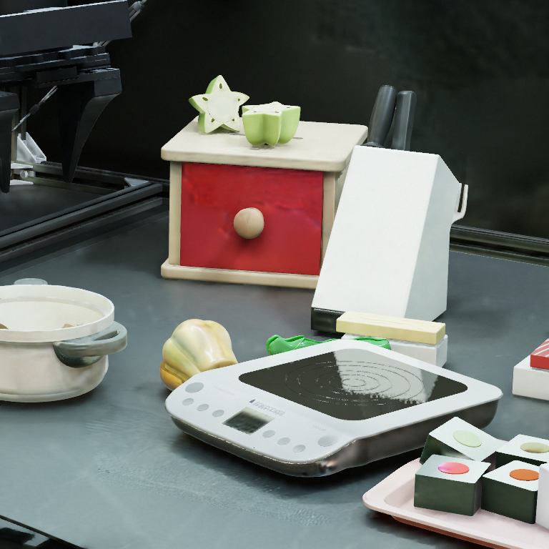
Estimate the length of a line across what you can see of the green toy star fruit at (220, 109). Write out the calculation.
Actual size ≈ 4.7 cm
Edge pixels: (198, 127), (241, 93)
Size in the image = √((241 - 198)² + (127 - 93)²) = 55 px
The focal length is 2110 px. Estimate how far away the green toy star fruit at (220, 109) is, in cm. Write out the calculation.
Distance from the camera = focal length × actual size / size in the image = 2110 × 4.7 / 55 = 180.3 cm
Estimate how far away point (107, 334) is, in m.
1.413
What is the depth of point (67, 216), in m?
1.844
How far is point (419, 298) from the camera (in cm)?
158.5
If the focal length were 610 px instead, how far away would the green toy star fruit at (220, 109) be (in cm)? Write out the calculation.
Distance from the camera = focal length × actual size / size in the image = 610 × 4.7 / 55 = 52.1 cm
